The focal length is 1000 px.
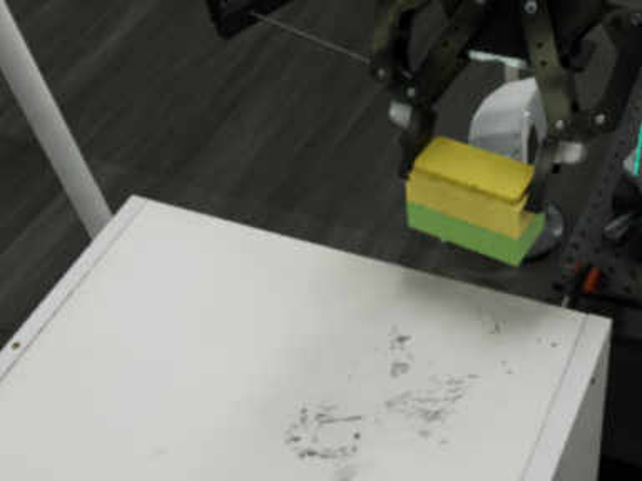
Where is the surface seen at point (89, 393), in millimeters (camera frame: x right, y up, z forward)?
(-126, -83, 546)

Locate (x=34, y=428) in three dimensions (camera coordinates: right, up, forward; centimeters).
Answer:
(-15.2, -10.0, 53.5)

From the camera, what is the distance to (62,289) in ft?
1.973

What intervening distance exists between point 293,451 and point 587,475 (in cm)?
19.4

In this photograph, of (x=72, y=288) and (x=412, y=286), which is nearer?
(x=412, y=286)

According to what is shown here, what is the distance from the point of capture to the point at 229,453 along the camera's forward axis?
50.5 cm

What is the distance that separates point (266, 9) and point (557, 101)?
0.727 m

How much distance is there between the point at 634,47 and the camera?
0.454 meters

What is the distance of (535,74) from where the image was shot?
47.2cm

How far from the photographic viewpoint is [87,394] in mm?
545

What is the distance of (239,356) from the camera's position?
547 millimetres

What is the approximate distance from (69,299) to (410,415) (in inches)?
8.70

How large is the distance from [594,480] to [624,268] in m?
0.606

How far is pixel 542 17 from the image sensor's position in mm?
468

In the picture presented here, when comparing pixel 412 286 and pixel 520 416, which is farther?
pixel 412 286

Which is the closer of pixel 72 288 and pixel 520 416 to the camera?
pixel 520 416

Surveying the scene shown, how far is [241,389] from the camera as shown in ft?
1.744
